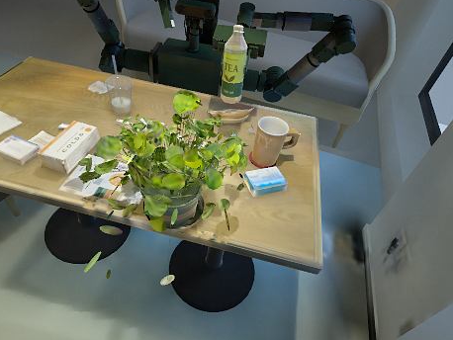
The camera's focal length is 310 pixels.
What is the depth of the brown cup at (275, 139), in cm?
89.2
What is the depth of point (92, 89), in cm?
113.0
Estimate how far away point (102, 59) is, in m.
1.353
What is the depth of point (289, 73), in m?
1.213
